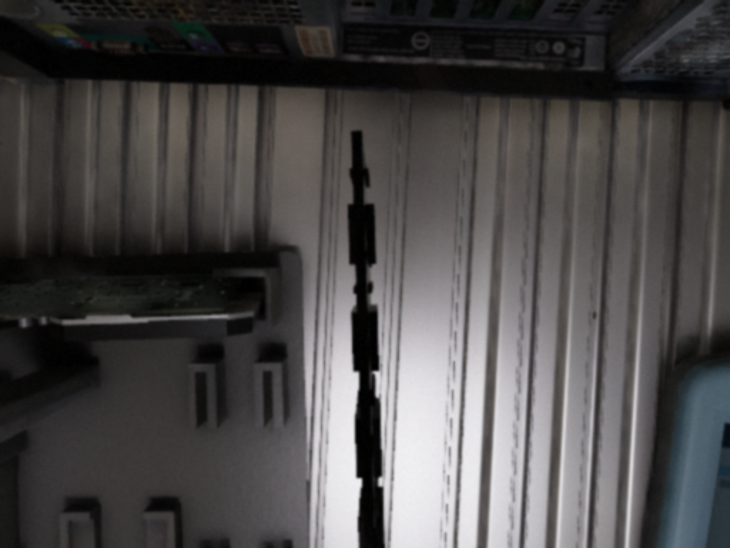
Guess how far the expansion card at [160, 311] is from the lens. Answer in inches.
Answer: Relative to the camera, the expansion card at [160, 311] sits at a depth of 9.5 inches.
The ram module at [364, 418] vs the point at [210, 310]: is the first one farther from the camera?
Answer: no
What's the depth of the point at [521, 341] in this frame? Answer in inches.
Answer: Looking through the camera, the point at [521, 341] is about 13.0 inches away.
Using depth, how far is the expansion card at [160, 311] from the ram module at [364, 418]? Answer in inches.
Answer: The real-world distance between the expansion card at [160, 311] and the ram module at [364, 418] is approximately 7.7 inches.
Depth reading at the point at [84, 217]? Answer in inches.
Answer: The z-distance from the camera to the point at [84, 217] is 12.7 inches.
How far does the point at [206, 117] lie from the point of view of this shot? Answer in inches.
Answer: The camera is separated from the point at [206, 117] by 12.6 inches.
